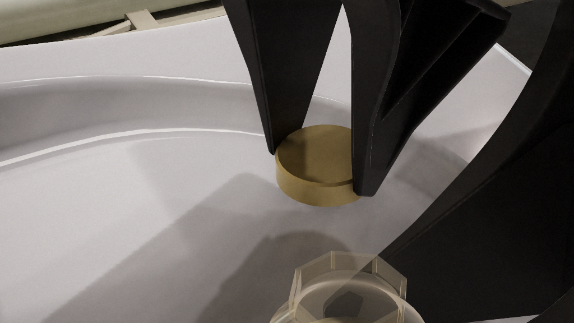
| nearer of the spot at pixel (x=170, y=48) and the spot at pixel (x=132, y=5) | spot at pixel (x=170, y=48) |
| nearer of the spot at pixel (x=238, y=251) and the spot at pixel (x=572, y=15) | spot at pixel (x=572, y=15) |
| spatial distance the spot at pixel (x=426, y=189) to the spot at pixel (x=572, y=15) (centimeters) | 15.4 |
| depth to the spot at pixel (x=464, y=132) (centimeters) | 40.7 |
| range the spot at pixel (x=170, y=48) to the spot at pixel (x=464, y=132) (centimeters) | 13.6 |
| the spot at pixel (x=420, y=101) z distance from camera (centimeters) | 35.5 |
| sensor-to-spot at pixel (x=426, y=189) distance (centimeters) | 39.8 |
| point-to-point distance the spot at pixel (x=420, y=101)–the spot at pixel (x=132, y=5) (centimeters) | 115.8 |
